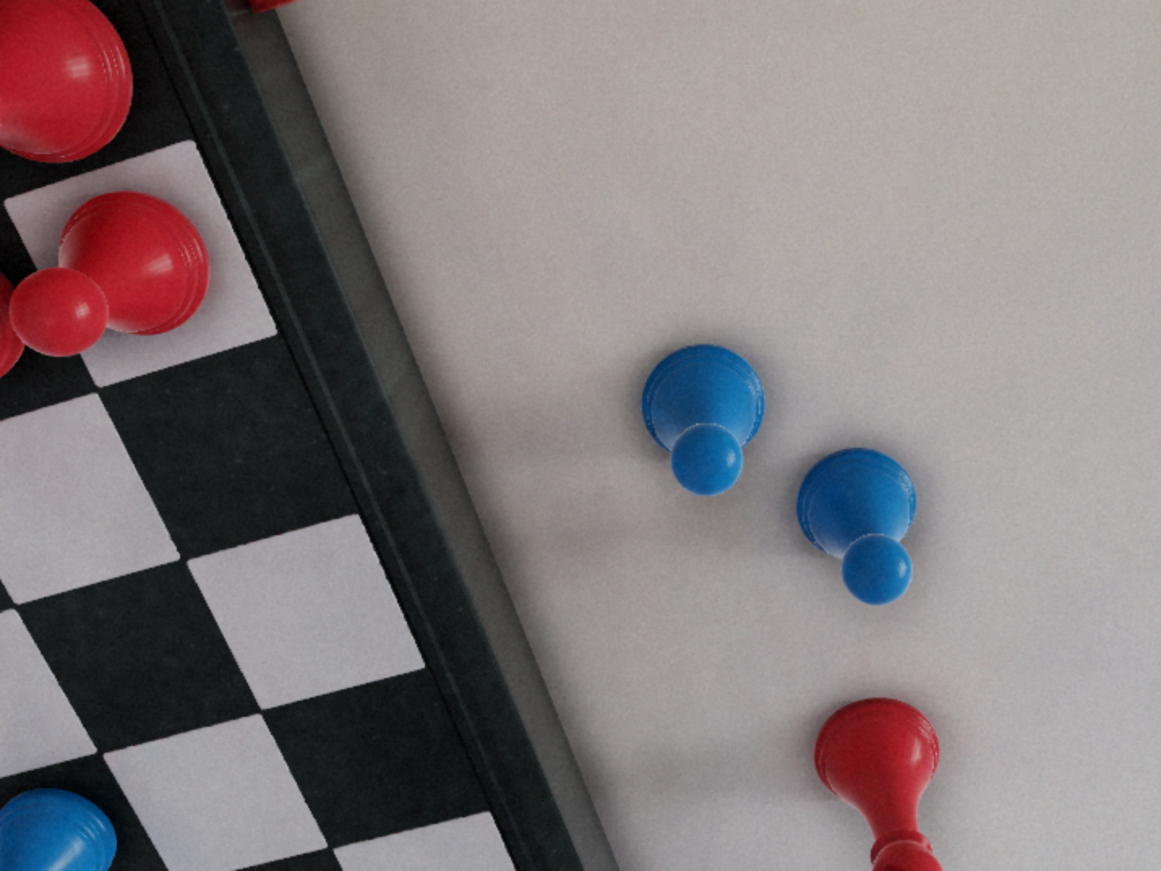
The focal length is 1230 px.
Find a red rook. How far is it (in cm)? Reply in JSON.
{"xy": [44, 67], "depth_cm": 11.1}
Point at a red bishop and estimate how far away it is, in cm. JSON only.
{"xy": [895, 742], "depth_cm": 16.2}
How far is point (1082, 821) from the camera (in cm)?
17.4
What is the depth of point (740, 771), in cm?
17.2
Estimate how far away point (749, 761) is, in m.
0.171
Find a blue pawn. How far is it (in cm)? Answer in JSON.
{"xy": [858, 484], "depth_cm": 14.8}
